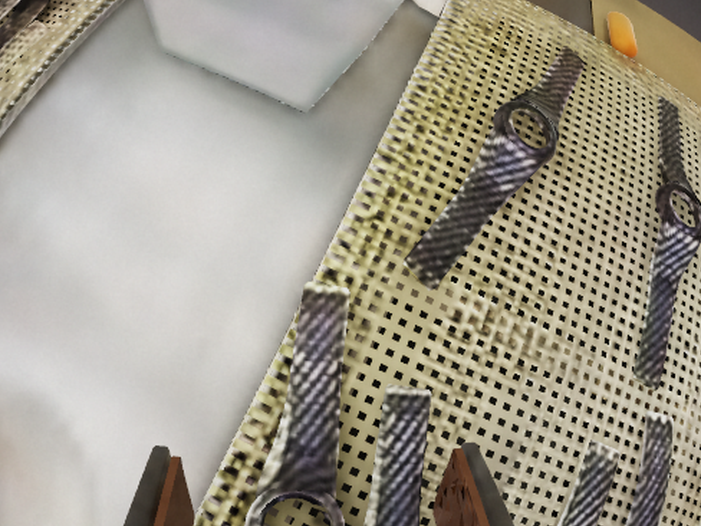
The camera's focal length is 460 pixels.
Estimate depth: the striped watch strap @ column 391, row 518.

0.162 m

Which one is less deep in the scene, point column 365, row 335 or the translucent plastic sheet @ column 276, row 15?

point column 365, row 335

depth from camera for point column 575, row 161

0.240 m

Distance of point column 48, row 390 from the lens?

0.172 m

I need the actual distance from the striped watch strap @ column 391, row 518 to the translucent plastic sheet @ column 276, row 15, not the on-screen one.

0.283 m

